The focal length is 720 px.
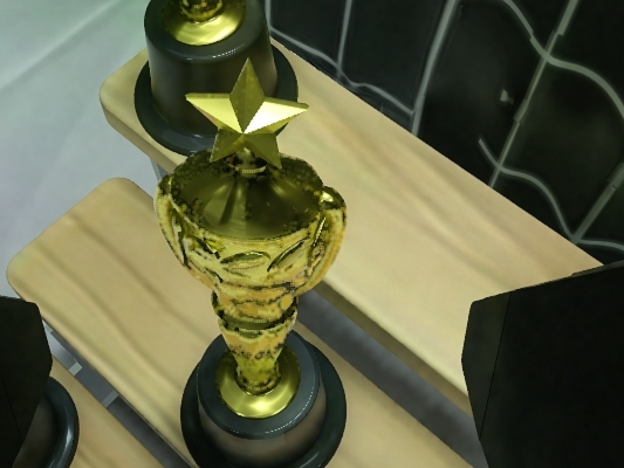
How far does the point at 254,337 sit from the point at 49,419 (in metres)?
0.128

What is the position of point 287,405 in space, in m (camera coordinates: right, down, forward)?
(-0.006, 0.044, 0.185)

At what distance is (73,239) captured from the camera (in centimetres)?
24.5

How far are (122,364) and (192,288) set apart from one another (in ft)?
0.107

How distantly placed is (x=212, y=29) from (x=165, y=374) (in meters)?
0.105

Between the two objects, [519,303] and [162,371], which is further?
[162,371]

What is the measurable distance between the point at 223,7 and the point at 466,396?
4.64 inches

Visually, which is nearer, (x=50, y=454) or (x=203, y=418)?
(x=203, y=418)

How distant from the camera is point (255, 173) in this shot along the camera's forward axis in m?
0.109

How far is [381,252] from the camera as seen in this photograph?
196 millimetres

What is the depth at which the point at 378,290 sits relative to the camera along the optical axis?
19.1 centimetres

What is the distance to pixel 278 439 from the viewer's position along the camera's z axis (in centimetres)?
18.5

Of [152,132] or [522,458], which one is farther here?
[152,132]

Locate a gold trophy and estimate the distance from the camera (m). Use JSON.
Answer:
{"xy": [259, 383], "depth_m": 0.181}

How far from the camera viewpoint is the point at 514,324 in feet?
0.263

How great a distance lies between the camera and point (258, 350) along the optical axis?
155mm

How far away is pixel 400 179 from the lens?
8.17 inches

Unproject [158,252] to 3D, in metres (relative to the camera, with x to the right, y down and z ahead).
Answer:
(-0.052, 0.006, 0.243)
